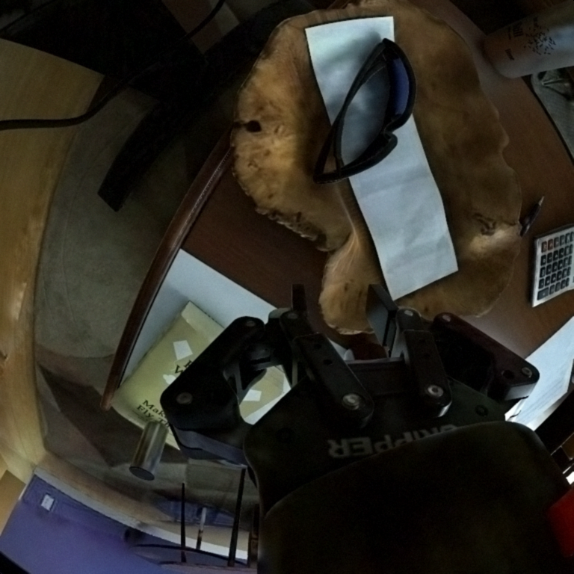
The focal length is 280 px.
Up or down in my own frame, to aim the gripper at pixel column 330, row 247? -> In the end effector's frame, the vertical direction toward pixel column 330, row 247 is up.
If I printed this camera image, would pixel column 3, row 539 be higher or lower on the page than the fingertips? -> In the camera image, pixel column 3, row 539 appears lower than the fingertips.
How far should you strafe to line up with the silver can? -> That's 18.1 centimeters to the right.
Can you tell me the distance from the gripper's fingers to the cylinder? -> 29.5 centimeters in a straight line.
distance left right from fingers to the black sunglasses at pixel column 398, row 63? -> 6.0 centimeters to the right, more or less.
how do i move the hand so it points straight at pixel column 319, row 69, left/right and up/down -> You'd go 0.4 centimeters to the left and 16.0 centimeters up.
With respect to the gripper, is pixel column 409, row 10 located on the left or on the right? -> Right, judging by the image.
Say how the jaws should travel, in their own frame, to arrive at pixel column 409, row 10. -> In the end effector's own frame, reaching pixel column 409, row 10 takes a move of 7.0 centimeters to the right, 22.7 centimeters up and 5.4 centimeters forward.
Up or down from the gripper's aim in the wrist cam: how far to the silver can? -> Go 23.0 centimeters up.
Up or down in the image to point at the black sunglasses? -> Up, toward the black sunglasses.
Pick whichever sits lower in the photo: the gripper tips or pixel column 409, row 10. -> In the photo, the gripper tips appear lower than pixel column 409, row 10.
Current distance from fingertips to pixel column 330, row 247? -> I estimate 5.3 centimeters.
